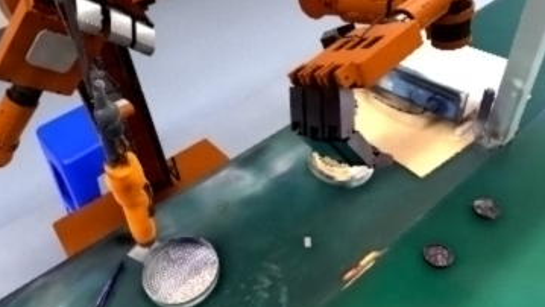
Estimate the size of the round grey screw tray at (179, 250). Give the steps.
True size: about 11.7 cm
Edge pixels: (152, 300), (209, 244)
Apparent size = sqrt((209 - 152)^2 + (300 - 244)^2) = 80 px
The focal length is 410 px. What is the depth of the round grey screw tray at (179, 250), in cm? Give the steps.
Distance from the camera = focal length * true size / apparent size = 410 * 11.7 / 80 = 60.0 cm
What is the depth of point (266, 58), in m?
2.573
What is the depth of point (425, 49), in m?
0.898
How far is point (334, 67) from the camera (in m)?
0.531
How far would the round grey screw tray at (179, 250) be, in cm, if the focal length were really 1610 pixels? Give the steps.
Distance from the camera = focal length * true size / apparent size = 1610 * 11.7 / 80 = 235.5 cm
